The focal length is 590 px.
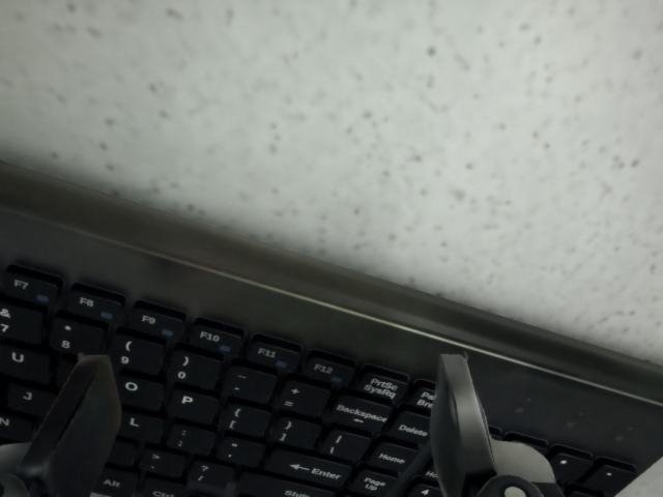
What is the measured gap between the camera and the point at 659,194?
7.17 inches

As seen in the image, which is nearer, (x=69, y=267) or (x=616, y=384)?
(x=69, y=267)

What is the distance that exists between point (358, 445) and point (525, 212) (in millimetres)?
100

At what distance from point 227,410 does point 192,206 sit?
71 mm

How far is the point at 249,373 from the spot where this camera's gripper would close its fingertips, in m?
0.03

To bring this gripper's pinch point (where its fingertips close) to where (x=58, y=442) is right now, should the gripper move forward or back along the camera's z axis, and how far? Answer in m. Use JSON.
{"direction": "back", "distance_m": 0.043}

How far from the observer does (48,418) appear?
130 mm

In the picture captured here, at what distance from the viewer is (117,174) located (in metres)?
0.18

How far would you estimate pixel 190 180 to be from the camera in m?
0.18

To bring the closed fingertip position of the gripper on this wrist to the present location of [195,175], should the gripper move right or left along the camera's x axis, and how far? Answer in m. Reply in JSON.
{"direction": "left", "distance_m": 0.026}

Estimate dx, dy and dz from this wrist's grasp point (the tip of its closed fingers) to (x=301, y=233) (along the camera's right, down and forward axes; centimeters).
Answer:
(0.6, -3.5, 2.1)

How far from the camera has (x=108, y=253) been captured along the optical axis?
0.17 meters

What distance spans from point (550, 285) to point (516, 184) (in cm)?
4.1

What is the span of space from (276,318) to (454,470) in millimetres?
73

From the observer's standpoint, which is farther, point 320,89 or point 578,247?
point 578,247

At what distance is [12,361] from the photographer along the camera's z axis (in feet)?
0.62

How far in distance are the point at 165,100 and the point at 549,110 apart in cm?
11.0

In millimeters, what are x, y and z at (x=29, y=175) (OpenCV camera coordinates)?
(-87, -21, 169)

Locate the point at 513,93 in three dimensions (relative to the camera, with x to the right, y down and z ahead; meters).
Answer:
(0.051, -0.044, 0.166)

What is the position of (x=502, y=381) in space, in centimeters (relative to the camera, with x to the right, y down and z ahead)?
(5.6, 4.4, 19.2)

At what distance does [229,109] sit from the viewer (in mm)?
168

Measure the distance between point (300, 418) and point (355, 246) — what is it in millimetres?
63

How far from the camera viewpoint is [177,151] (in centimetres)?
17.5

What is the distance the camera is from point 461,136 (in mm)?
173
